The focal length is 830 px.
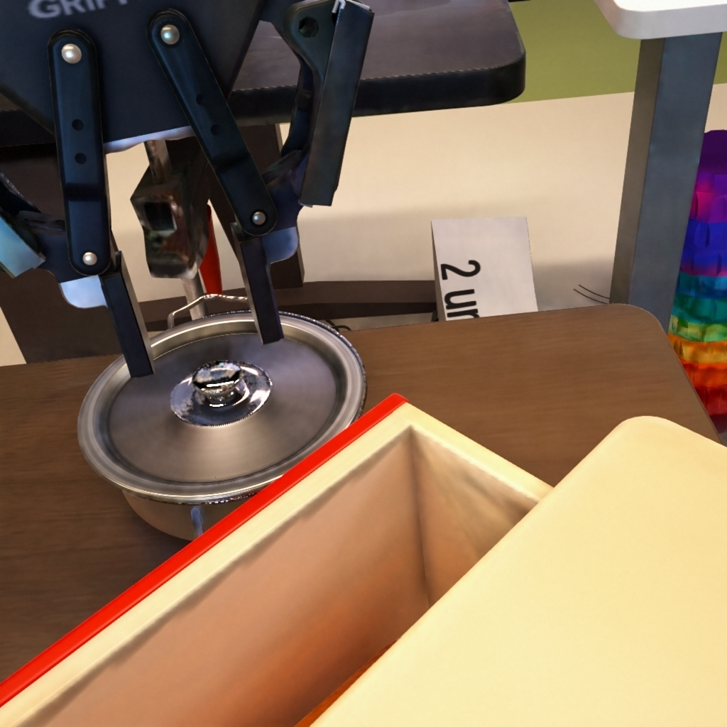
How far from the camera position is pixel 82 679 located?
0.14 m

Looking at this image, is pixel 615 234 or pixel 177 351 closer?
pixel 177 351

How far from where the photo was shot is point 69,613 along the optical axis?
0.871 feet

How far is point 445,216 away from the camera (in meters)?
1.78

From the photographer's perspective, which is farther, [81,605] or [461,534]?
[81,605]

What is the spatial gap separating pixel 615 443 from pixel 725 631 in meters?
0.04

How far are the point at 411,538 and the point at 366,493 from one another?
0.03 m

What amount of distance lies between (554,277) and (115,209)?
3.424 feet

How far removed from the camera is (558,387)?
1.066 ft

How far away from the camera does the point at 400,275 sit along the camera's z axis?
1.63m

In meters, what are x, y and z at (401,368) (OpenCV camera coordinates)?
(0.016, 0.002, 0.342)

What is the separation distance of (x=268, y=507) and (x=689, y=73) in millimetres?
857

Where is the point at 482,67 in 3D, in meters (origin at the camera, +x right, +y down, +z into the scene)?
(0.055, -0.136, 0.383)

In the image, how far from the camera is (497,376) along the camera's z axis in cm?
33.3

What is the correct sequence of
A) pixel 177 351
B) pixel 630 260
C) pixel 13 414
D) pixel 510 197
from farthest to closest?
1. pixel 510 197
2. pixel 630 260
3. pixel 13 414
4. pixel 177 351

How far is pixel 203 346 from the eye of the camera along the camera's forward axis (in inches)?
12.47

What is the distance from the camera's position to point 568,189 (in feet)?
5.98

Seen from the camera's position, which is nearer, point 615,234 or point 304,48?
point 304,48

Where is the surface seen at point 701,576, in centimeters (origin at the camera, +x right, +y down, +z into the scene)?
(5.1, 3.2, 12.7)

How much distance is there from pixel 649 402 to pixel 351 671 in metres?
0.17

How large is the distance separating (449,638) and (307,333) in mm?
201

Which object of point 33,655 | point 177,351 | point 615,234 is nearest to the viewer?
point 33,655

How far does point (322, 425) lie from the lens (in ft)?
0.91
